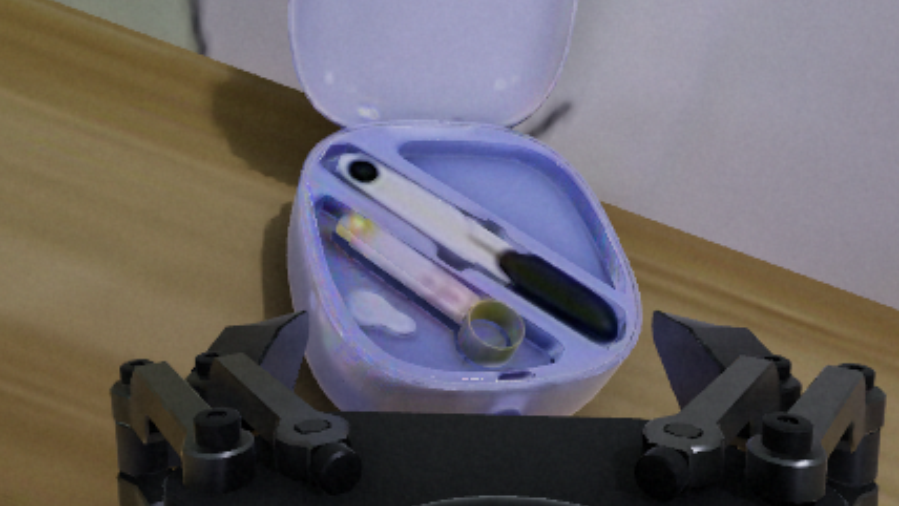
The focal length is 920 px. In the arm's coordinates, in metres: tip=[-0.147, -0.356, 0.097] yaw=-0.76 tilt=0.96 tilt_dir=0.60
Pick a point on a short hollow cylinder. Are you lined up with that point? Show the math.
Short hollow cylinder: at (479, 355)
Where the gripper would land, going straight down: (397, 466)
Offset right in the image ~ 0.017 m
Offset up in the image ~ 0.023 m
Image right, in the arm's axes = (cos(yaw), sin(yaw)) = (cos(-0.76), sin(-0.76)) = (0.725, -0.689)
Image up, in the arm's axes = (-sin(yaw), cos(yaw)) = (0.689, 0.725)
Move = offset right * image right + offset up * image up = 0.017 * (0.725, -0.689) + 0.023 * (0.689, 0.725) = (0.028, 0.005) m
Target = tip + move = (-0.147, -0.356) + (0.028, 0.005) = (-0.119, -0.351) m
Distance to move = sqrt(0.028**2 + 0.005**2) = 0.028 m
Lined up (within 0.02 m)? 0.028 >= 0.02, so no
